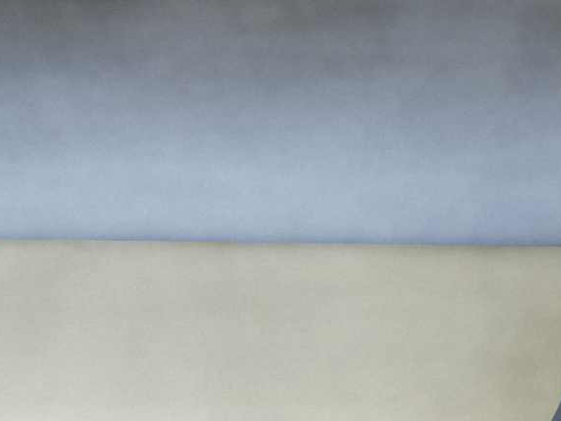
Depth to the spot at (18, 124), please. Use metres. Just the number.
0.301

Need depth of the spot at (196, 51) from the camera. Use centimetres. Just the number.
28.0

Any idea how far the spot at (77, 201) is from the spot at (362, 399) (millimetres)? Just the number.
189

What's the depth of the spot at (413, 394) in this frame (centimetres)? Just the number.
26.0

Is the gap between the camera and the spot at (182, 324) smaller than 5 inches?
No.

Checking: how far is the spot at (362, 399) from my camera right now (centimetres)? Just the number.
25.7

